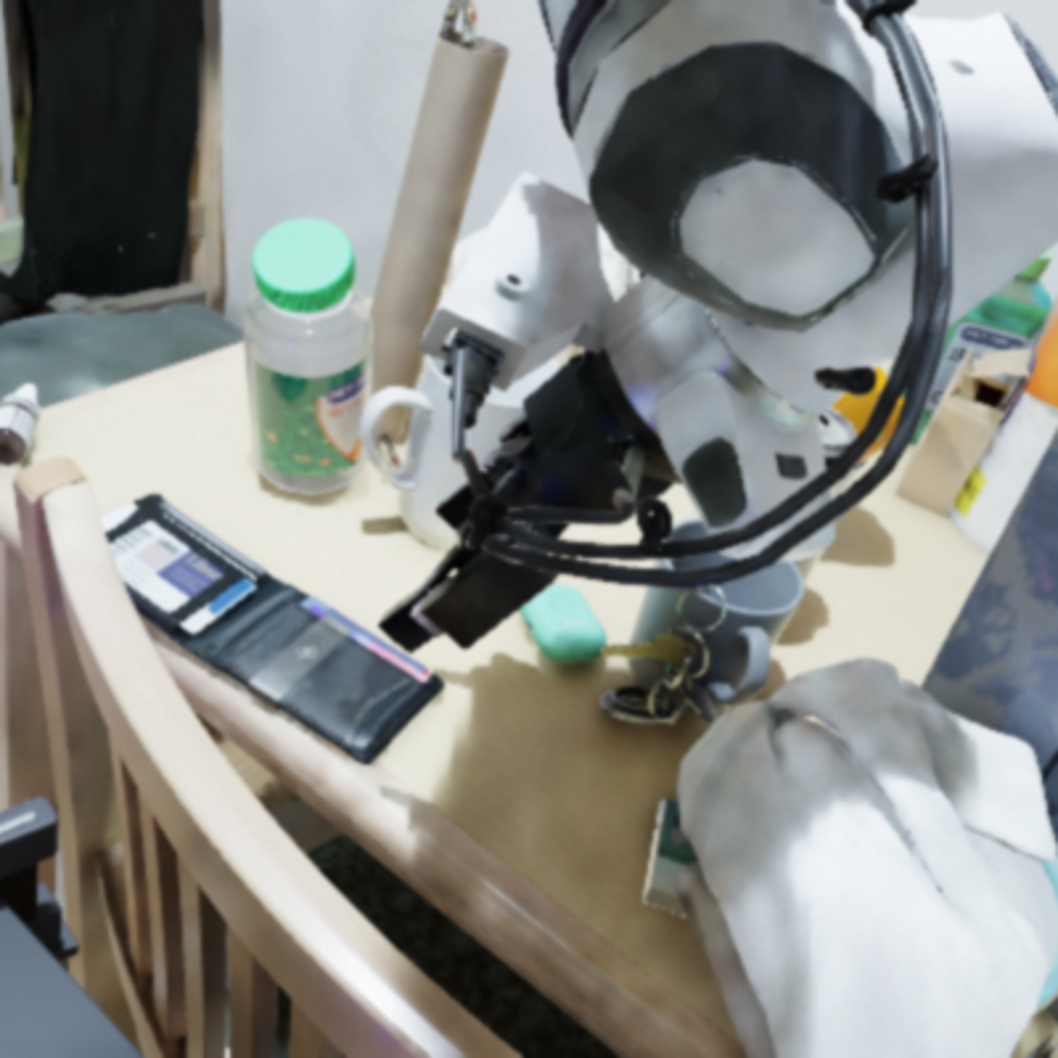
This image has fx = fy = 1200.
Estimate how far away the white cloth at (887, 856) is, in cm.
55.8
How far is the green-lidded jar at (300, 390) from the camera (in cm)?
75.1
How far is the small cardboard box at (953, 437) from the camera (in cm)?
96.9
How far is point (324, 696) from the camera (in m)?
0.65
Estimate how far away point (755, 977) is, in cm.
51.3
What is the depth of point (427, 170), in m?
0.76
